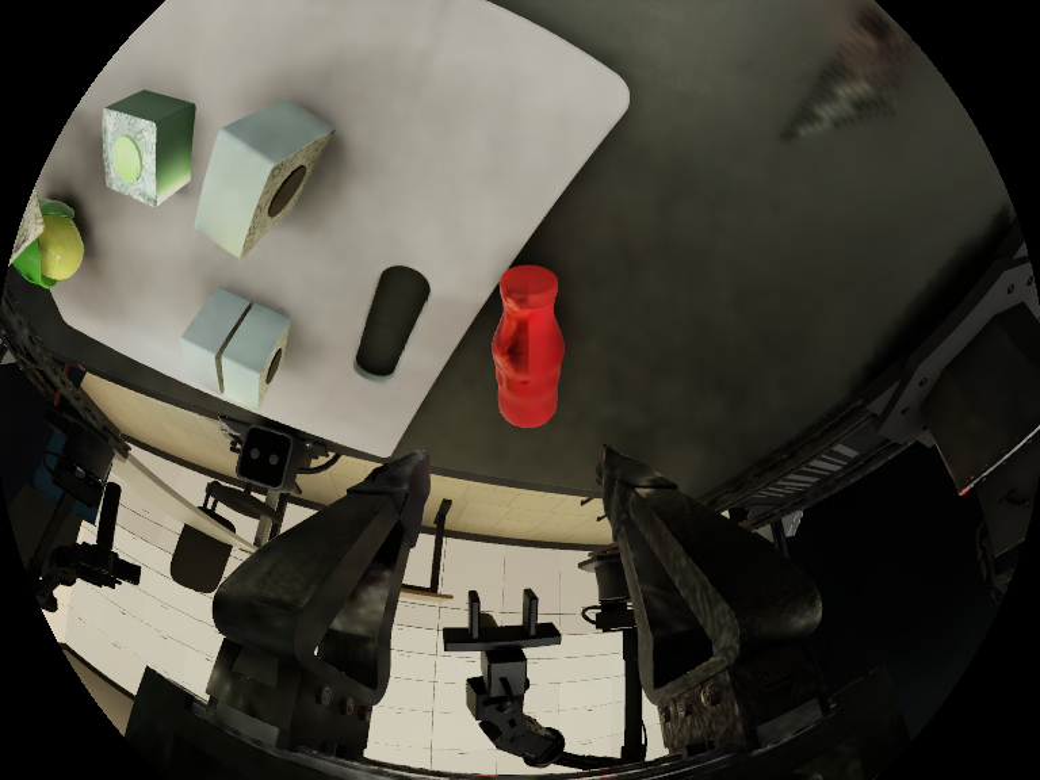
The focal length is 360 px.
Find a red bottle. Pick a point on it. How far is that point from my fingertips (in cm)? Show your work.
Where the fingertips would meet: pixel (513, 456), depth ≈ 11.7 cm
Red bottle: pixel (513, 348), depth ≈ 13.6 cm
Ahead = object depth - fingertip depth = 13.6 - 11.7 = 1.9 cm
Right of the fingertips ≈ 0.0 cm
Down from the fingertips ≈ -3.7 cm
Distance = sqrt(ahead^2 + right^2 + down^2) = sqrt(1.9^2 + 0.0^2 + (-3.7)^2) = 4.2 cm
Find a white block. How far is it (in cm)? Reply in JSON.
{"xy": [248, 155], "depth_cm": 5.7}
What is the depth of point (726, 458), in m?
0.269
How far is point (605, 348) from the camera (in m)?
0.174
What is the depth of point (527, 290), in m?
0.120
